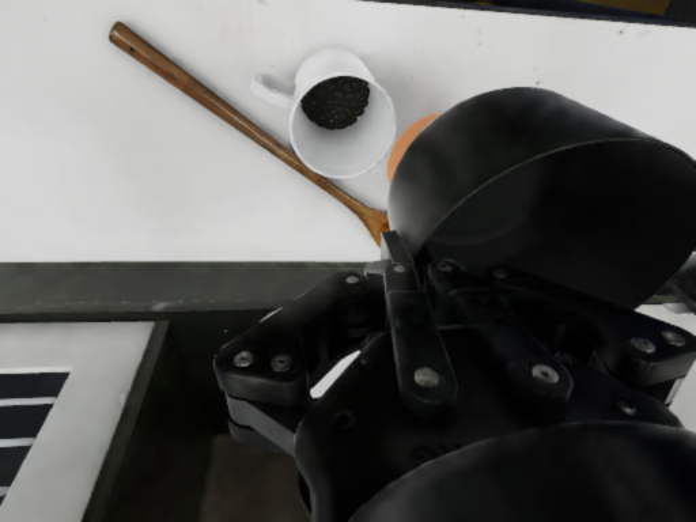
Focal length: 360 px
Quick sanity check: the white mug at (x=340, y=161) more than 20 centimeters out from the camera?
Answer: Yes
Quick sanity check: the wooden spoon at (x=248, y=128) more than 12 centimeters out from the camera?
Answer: Yes
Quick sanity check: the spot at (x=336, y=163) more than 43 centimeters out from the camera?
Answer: No
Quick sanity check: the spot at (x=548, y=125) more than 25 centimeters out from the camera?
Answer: No
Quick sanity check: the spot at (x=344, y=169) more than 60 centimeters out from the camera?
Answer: No
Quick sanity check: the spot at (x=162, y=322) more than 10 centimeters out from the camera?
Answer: Yes
